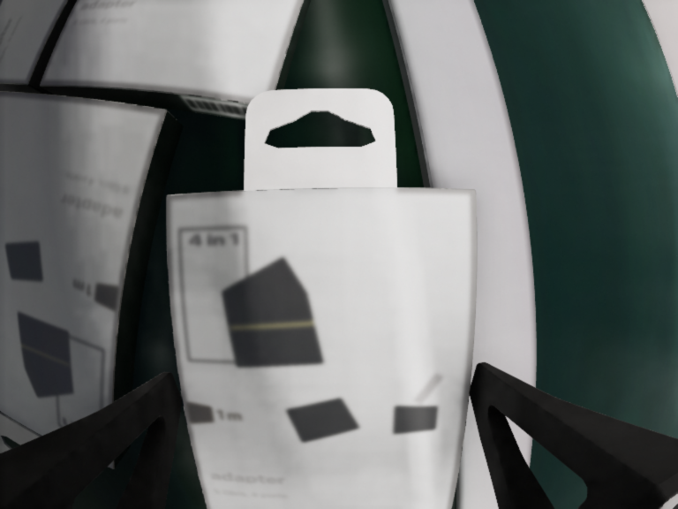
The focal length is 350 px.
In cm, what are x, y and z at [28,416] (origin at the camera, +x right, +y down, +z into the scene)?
(-12.6, 6.6, 9.2)

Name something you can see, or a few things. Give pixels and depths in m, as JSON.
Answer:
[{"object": "white box", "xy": [363, 389], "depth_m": 0.103}]

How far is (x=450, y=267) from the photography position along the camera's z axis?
102 millimetres

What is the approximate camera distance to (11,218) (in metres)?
0.089

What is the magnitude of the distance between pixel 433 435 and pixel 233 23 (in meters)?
0.153

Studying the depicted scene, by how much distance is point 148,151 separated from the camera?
0.312ft

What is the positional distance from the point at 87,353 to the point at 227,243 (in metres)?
0.065

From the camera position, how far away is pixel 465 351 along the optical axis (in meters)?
0.103

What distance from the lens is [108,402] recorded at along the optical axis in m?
0.097

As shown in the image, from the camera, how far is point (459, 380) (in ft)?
0.341

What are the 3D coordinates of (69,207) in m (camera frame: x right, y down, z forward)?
(-0.090, -0.016, 0.092)

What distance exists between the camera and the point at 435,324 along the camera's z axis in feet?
0.336

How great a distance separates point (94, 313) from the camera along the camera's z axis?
9.5 cm

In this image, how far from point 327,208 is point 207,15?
0.260 ft

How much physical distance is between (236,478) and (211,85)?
13.2 centimetres
